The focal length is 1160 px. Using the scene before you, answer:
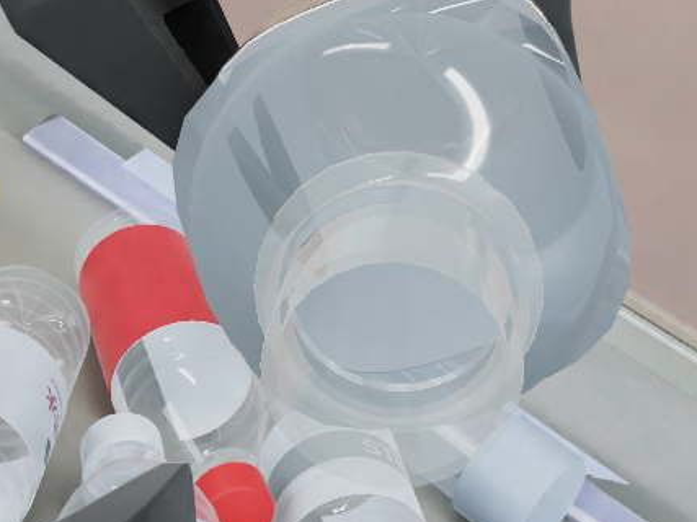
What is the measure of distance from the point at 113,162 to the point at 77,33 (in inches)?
23.12

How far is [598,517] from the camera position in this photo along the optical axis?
2.089 feet

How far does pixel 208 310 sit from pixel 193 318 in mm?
14

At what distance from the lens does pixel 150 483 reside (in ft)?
0.314

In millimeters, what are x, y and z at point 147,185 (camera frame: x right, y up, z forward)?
(-130, 49, 761)

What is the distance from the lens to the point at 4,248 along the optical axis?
632 millimetres

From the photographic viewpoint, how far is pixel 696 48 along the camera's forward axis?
56.9 cm

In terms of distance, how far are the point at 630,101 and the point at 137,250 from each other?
0.845 feet

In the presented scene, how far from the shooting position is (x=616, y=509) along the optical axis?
637 millimetres

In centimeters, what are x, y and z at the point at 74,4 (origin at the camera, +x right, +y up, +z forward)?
(-4.5, 4.2, 19.2)

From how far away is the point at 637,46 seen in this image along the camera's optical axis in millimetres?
583

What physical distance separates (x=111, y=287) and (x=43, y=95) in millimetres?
407

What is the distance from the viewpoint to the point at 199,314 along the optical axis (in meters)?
0.514

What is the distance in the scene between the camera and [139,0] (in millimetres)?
199
